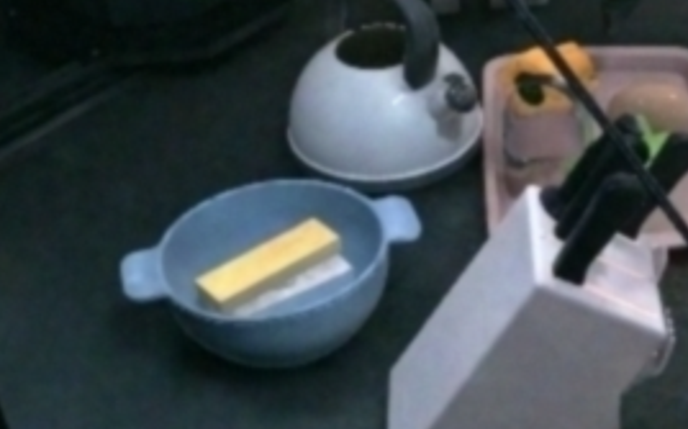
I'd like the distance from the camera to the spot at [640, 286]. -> 57.1 centimetres
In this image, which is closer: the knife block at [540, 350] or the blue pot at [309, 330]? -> The knife block
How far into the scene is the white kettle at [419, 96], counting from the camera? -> 81.0 centimetres
